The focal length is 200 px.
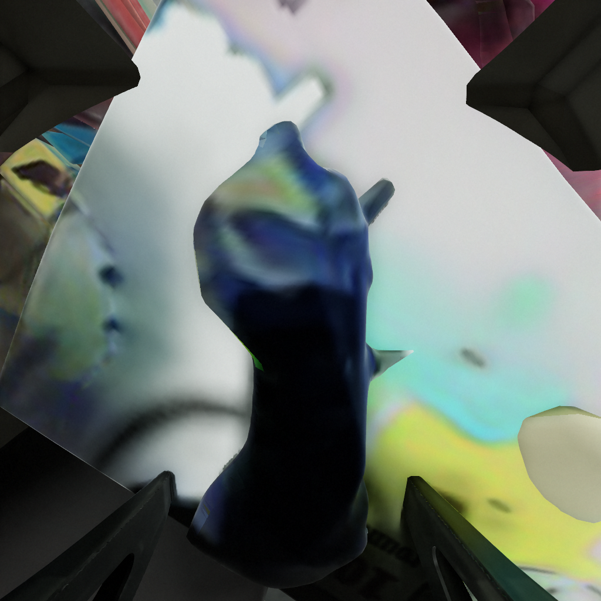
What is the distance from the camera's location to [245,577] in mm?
63

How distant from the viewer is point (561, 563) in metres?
0.078

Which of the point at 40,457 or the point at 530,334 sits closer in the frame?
the point at 530,334

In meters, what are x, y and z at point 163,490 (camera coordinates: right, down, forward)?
(-0.050, 0.069, 0.071)

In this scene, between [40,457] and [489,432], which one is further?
[40,457]

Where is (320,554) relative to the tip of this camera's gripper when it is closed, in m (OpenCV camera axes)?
(0.010, 0.000, -0.022)

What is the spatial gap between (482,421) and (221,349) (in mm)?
93

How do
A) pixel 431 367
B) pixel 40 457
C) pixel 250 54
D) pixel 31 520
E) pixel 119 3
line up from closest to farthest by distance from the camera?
pixel 250 54
pixel 431 367
pixel 119 3
pixel 31 520
pixel 40 457

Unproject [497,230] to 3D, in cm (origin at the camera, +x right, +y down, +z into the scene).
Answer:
(5.6, -2.0, 5.6)

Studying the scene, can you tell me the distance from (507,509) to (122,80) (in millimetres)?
143

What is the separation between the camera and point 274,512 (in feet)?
0.170

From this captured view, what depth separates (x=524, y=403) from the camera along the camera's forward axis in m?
0.067

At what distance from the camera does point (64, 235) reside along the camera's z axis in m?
0.054

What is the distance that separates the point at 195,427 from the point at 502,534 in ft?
0.418

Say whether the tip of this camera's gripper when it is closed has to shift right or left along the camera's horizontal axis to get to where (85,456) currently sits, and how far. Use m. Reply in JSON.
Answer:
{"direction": "left", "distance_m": 0.078}

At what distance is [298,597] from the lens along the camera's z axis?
0.094 meters

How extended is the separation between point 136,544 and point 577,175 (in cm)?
21.9

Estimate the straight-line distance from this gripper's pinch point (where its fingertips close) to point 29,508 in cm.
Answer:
31.5

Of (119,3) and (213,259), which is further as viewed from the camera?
(119,3)

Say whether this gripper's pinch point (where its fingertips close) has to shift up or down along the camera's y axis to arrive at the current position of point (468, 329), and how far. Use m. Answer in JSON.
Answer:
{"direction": "up", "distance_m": 0.064}

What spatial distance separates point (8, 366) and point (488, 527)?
18.6cm

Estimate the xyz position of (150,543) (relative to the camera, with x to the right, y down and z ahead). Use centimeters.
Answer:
(-5.0, 8.2, 6.6)

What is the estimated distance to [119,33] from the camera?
5.39 inches

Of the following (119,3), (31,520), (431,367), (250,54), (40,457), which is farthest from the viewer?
(40,457)

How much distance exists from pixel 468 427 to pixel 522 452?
0.85 inches

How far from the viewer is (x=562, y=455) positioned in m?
0.065

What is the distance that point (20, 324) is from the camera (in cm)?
6.2
